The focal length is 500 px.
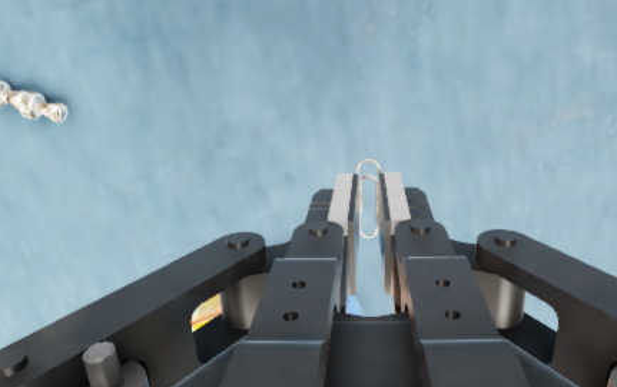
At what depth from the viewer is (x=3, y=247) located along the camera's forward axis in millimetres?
261

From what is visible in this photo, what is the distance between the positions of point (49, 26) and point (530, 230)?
0.748 ft

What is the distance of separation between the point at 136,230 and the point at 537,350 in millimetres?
198

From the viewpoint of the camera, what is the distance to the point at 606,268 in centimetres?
22.8

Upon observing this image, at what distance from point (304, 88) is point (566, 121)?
0.368ft

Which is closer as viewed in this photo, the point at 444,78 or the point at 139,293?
the point at 139,293

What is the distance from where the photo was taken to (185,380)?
78 mm

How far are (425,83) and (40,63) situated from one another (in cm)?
16.4

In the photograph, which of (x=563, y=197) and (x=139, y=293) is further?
(x=563, y=197)

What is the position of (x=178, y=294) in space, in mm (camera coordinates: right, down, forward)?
(-25, 19, 97)

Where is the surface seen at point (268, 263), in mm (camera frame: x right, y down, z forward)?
(-9, 16, 115)

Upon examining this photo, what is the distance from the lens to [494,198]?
22.1 centimetres

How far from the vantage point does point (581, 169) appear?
211 millimetres

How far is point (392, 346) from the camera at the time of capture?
8.0 centimetres

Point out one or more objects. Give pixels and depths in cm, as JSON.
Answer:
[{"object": "metal bead chain", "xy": [30, 103], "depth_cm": 21.5}]

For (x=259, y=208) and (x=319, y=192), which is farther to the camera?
(x=259, y=208)

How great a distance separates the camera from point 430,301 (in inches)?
3.16

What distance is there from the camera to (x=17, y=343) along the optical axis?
0.284 ft
